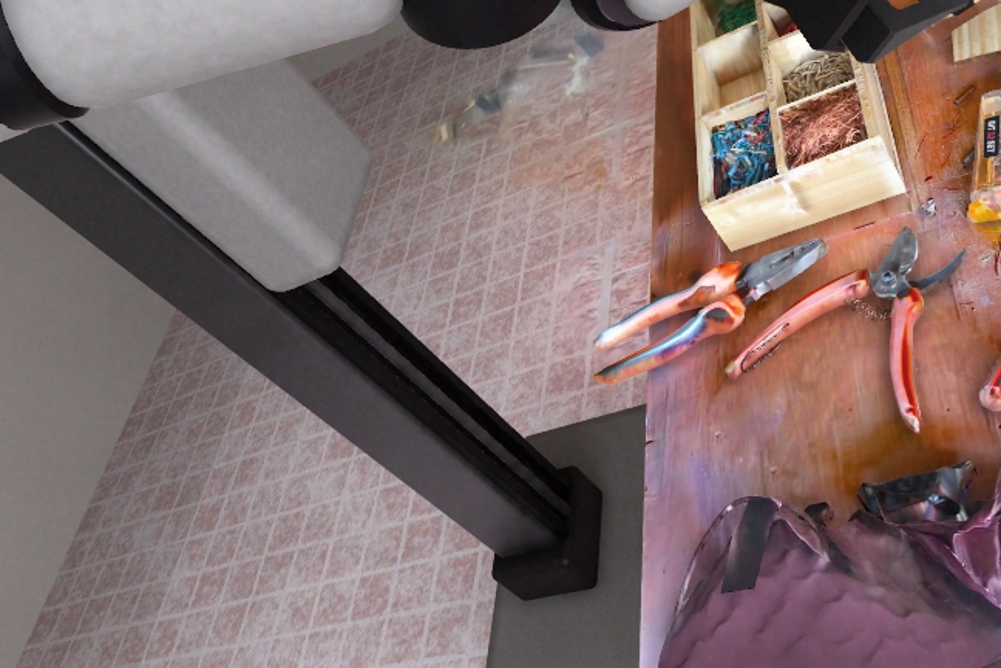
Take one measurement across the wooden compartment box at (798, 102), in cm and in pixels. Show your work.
Physical size ≈ 14.1 cm
Opposite edges: (695, 131), (875, 82)
Size in the image = sqrt((875 - 695)^2 + (131 - 82)^2) = 187 px
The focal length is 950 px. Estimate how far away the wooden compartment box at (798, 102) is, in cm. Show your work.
Distance = focal length * physical size / size in the image = 950 * 14.1 / 187 = 71.6 cm
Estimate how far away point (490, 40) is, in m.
0.33
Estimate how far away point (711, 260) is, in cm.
75.5
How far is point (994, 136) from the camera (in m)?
0.64
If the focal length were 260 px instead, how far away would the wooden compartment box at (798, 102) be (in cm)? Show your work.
Distance = focal length * physical size / size in the image = 260 * 14.1 / 187 = 19.6 cm
